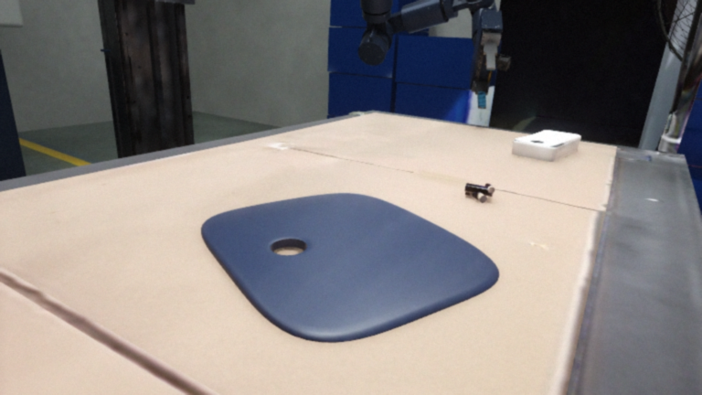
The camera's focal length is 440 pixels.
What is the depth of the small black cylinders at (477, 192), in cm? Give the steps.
Real span: about 3.5 cm
Endpoints: (465, 192), (493, 192)
Span in the image = 493 - 465 = 28 px
Depth = focal length * real span / span in the image = 440 * 3.5 / 28 = 55.0 cm
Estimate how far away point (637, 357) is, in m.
0.274
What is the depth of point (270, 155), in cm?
68.0
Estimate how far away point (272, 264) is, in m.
0.337
